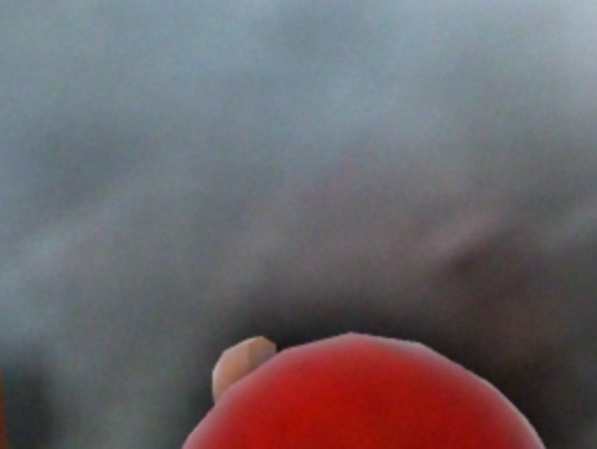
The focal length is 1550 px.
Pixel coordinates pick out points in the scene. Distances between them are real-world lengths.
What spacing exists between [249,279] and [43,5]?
0.57 inches

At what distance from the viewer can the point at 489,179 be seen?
0.067 m

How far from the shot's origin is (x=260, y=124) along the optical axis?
0.218 feet

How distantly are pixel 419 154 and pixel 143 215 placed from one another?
0.040ft

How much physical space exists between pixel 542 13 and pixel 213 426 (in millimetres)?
22

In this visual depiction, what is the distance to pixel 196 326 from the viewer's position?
0.070 m

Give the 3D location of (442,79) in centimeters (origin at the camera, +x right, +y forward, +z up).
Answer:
(0.6, 6.5, 0.6)

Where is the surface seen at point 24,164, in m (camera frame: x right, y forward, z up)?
(-0.012, 0.068, 0.003)

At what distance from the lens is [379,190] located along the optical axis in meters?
0.067

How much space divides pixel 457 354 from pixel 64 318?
0.058 ft

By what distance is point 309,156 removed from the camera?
6.7cm

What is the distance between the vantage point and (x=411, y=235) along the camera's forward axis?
0.222 feet

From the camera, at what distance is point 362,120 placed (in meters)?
0.066

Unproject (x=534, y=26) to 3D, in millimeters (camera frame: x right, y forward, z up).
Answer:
(10, 64, 8)

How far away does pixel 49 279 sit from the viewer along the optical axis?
0.228 ft

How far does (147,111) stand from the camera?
6.7cm
